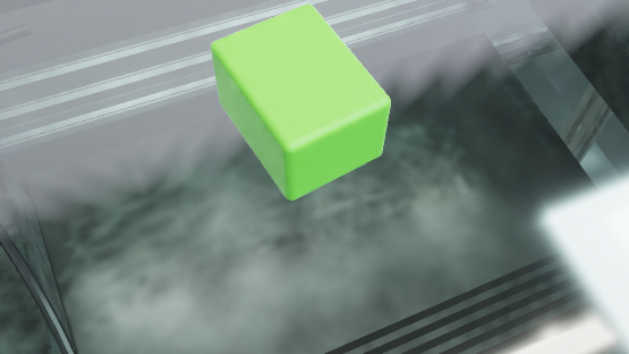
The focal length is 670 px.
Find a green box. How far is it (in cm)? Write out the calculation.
Pixel: (298, 128)
Endpoints: (252, 26), (353, 170)
Size in the image = sqrt((353 - 252)**2 + (170 - 26)**2) = 176 px
Physical size ~ 6.6 cm
Distance = focal length * physical size / size in the image = 670 * 6.6 / 176 = 25.1 cm
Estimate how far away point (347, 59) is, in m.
0.249
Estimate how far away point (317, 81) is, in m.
0.243
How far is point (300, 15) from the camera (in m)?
0.258
